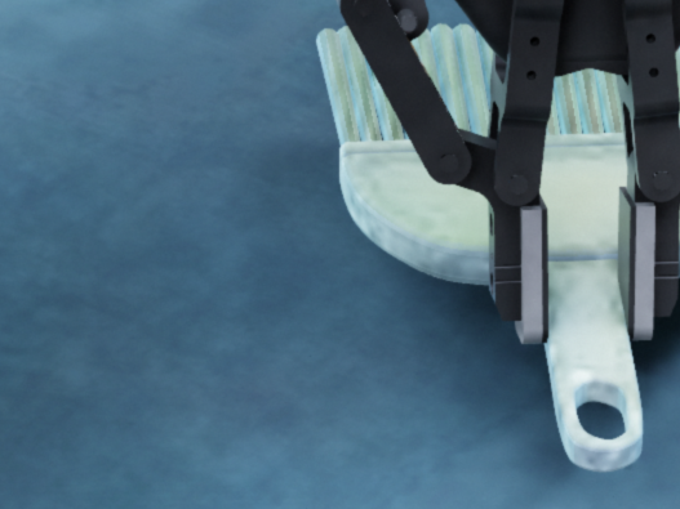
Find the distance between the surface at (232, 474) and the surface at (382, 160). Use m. 0.10
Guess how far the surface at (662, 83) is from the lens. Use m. 1.32
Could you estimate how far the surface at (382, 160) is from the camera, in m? 1.39
